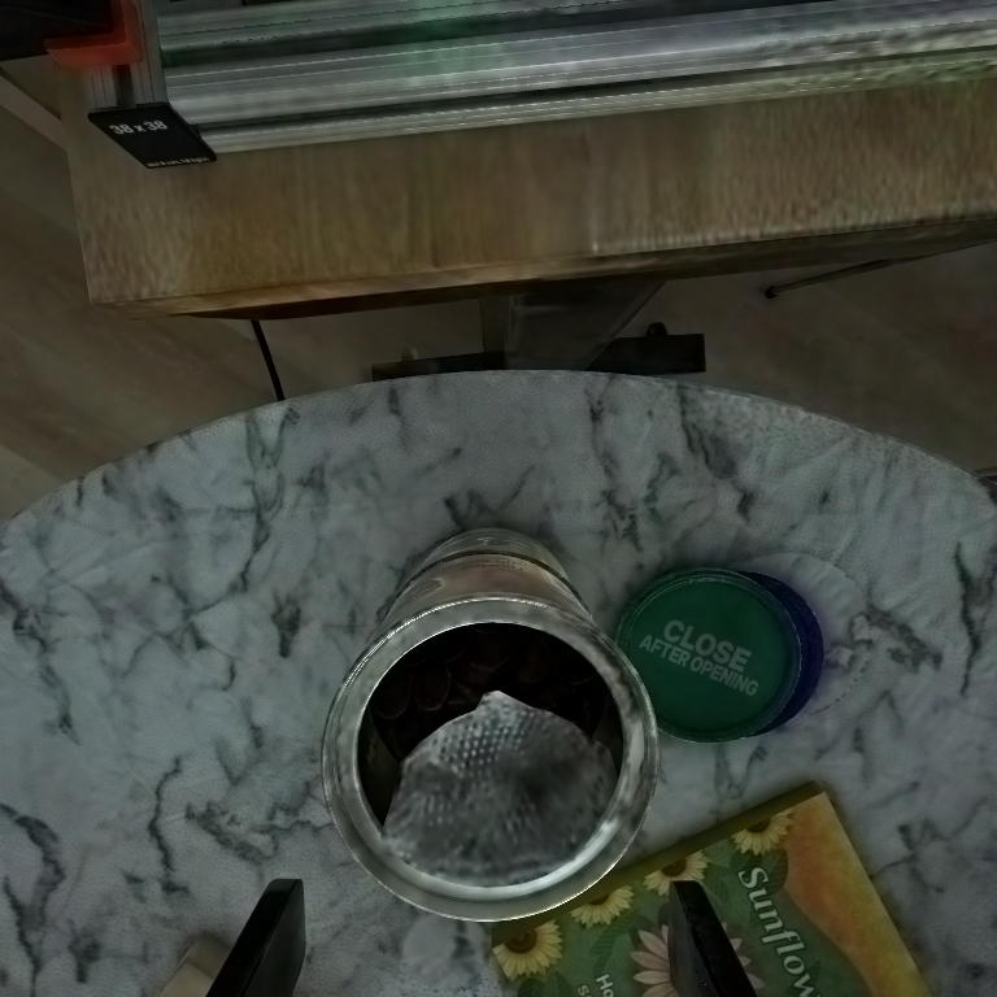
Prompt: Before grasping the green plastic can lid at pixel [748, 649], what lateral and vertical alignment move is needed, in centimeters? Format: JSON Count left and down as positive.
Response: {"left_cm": -12.5, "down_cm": -1.5}

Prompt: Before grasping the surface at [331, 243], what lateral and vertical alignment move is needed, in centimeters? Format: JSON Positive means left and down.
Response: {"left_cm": 8.6, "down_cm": -22.3}

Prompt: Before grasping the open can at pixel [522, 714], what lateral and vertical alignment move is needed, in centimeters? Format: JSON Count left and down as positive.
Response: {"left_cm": -1.0, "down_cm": -3.1}

